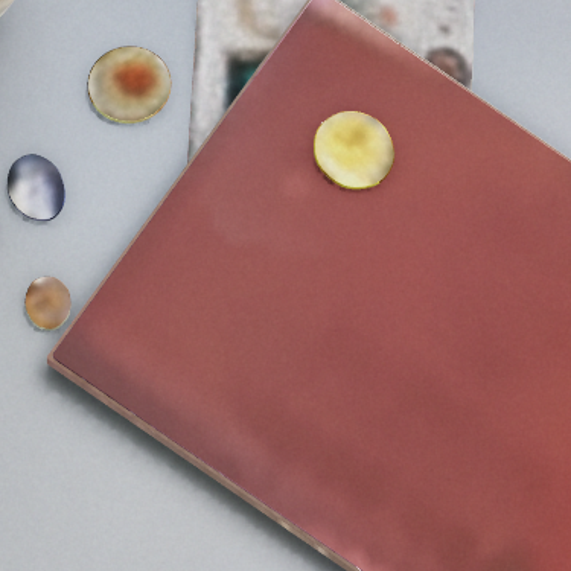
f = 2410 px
Question: What's the camera depth reading for the amber-brown oval disc at (52, 303)?
Answer: 1.30 m

Question: how far away is the round beige orange disc at (118, 81) from the amber-brown oval disc at (52, 303)
Answer: 0.13 m

Question: What's the depth of the yellow disc at (349, 159) in this frame?
Answer: 1.32 m

Question: Is the camera more than 0.79 m away from the large red book at (308, 326)?
Answer: Yes

Question: How far from the camera would you say the round beige orange disc at (118, 81) is?
Answer: 1.34 m

